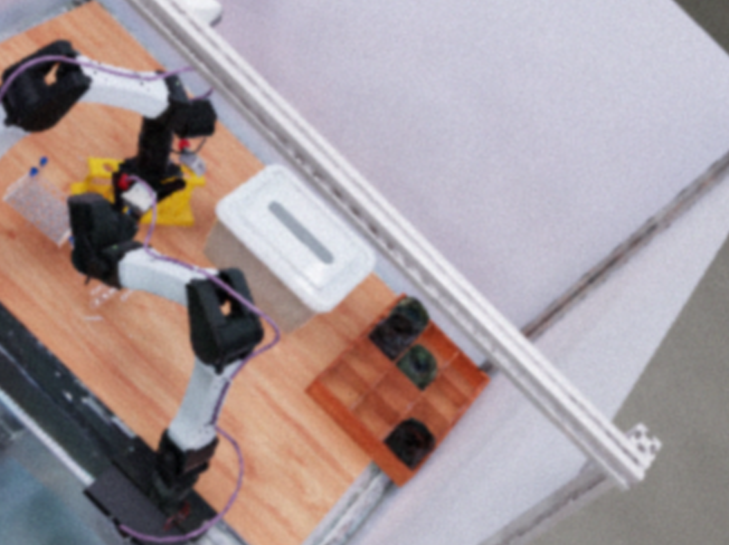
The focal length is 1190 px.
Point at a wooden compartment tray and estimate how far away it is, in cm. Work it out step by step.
Pixel: (365, 398)
Opposite edges: (353, 341), (447, 435)
Apparent size = sqrt((447 - 353)^2 + (435 - 341)^2) = 133 px
Actual size: about 26.8 cm
Depth = focal length * actual size / apparent size = 1190 * 26.8 / 133 = 239.8 cm
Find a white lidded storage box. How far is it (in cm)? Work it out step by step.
Pixel: (320, 280)
Opposite edges: (245, 183), (351, 290)
Apparent size = sqrt((351 - 245)^2 + (290 - 183)^2) = 151 px
Actual size: about 29.2 cm
Depth = focal length * actual size / apparent size = 1190 * 29.2 / 151 = 230.1 cm
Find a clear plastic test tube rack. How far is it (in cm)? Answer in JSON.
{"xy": [59, 211], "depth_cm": 217.6}
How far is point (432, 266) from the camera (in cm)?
114.6
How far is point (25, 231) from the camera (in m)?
2.156
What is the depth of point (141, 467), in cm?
199.4
